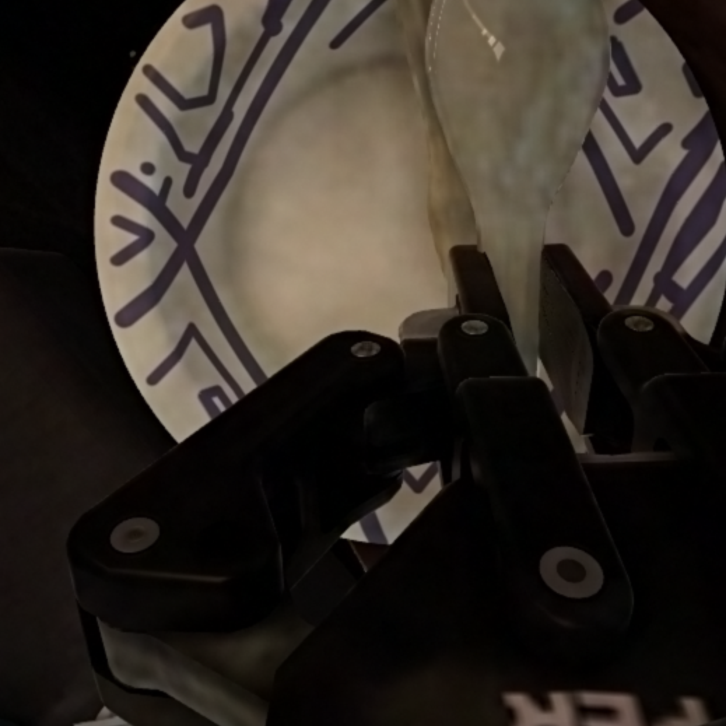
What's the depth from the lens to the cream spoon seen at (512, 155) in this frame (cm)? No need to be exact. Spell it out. fifteen centimetres
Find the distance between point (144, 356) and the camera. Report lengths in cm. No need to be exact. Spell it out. eighteen centimetres
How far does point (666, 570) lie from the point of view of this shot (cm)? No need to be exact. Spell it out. eight centimetres
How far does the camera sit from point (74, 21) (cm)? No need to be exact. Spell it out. one hundred twenty-one centimetres
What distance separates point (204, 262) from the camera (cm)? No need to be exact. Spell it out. twenty centimetres
